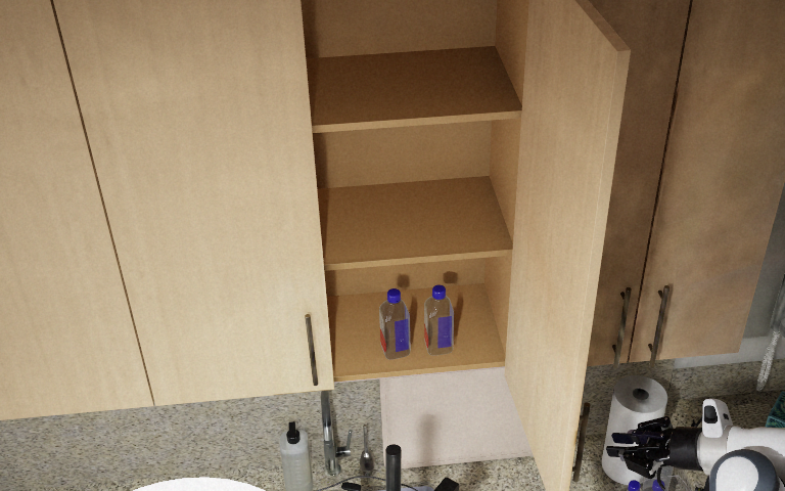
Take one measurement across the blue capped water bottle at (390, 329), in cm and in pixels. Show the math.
Physical size ~ 6.8 cm
Edges: (380, 330), (409, 329)
Size in pixels = sqrt((409 - 380)**2 + (330 - 329)**2) = 29 px
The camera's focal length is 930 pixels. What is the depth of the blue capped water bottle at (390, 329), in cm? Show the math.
Distance = focal length * physical size / size in pixels = 930 * 6.8 / 29 = 218.1 cm
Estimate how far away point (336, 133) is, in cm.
208.5
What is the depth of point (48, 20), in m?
1.545
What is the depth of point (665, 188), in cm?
188.3
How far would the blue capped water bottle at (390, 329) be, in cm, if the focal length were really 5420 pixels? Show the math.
Distance = focal length * physical size / size in pixels = 5420 * 6.8 / 29 = 1270.9 cm
